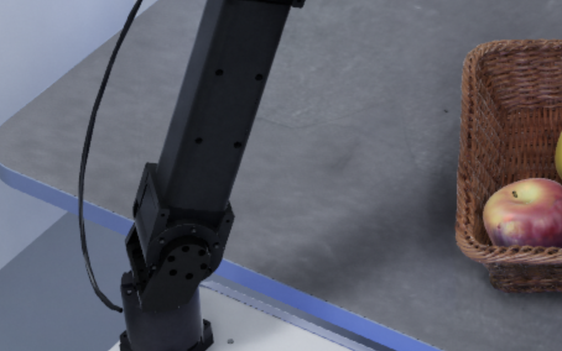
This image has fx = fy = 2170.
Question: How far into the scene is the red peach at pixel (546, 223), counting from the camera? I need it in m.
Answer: In camera coordinates, the red peach at pixel (546, 223) has a depth of 1.71 m.

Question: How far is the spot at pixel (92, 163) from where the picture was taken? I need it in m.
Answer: The z-distance from the camera to the spot at pixel (92, 163) is 1.94 m.

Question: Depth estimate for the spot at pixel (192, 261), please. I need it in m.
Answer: The distance from the camera to the spot at pixel (192, 261) is 1.63 m.

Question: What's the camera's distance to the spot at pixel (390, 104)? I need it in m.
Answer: The spot at pixel (390, 104) lies at roughly 1.97 m from the camera.

